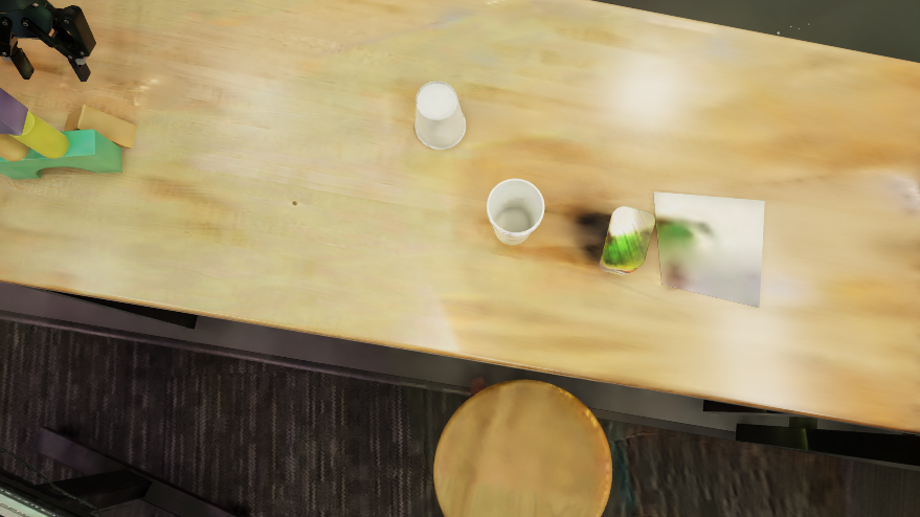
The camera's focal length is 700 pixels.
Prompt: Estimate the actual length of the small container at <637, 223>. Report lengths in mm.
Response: 90 mm

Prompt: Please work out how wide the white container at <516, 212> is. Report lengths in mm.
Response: 79 mm

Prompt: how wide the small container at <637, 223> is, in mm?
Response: 59 mm

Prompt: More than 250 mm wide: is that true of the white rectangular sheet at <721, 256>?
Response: No

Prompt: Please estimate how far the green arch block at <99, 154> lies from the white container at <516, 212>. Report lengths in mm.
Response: 581 mm

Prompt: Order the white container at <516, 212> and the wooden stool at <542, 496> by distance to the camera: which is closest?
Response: The white container

